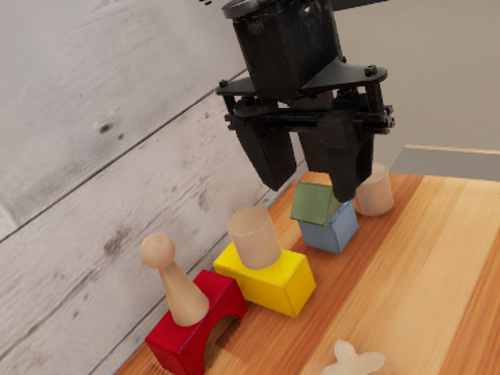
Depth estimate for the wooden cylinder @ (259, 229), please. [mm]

249 millimeters

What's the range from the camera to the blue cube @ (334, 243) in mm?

285 millimeters

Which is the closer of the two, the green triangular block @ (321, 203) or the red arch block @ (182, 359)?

The red arch block

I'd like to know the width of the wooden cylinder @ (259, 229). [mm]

28 millimeters

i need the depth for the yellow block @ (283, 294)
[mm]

248 millimeters

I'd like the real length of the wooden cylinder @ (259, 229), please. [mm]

40 millimeters

